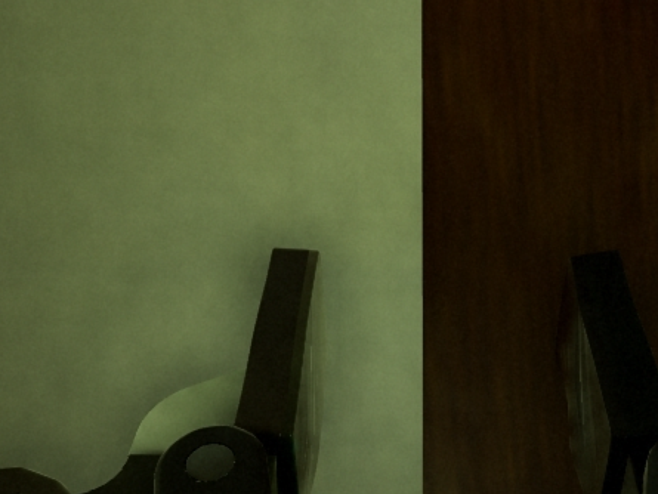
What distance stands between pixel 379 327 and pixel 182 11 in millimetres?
65

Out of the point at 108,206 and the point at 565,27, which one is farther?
the point at 565,27

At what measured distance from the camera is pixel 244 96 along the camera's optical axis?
149mm

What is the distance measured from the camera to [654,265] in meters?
0.180

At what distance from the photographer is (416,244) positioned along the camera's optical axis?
161mm

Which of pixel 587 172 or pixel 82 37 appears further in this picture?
pixel 587 172

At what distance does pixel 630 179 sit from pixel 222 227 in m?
0.084

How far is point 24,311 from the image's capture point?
0.145 metres

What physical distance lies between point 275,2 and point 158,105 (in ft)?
0.085

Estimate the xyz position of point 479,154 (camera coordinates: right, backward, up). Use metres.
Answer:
(0.029, -0.165, 0.018)

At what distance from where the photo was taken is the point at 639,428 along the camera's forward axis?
97 millimetres

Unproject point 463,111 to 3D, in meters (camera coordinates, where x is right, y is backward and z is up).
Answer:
(0.025, -0.163, 0.025)

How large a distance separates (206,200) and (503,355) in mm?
67

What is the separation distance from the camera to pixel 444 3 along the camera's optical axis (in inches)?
6.26

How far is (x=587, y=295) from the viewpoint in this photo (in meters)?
0.118

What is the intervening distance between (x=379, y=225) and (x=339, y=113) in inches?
0.84

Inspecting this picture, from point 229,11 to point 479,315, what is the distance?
0.074 meters

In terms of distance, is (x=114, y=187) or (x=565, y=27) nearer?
(x=114, y=187)

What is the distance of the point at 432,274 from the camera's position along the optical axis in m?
0.166

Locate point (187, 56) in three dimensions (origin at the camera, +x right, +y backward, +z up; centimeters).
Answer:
(-2.3, -14.5, 3.1)

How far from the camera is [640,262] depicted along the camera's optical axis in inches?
7.05
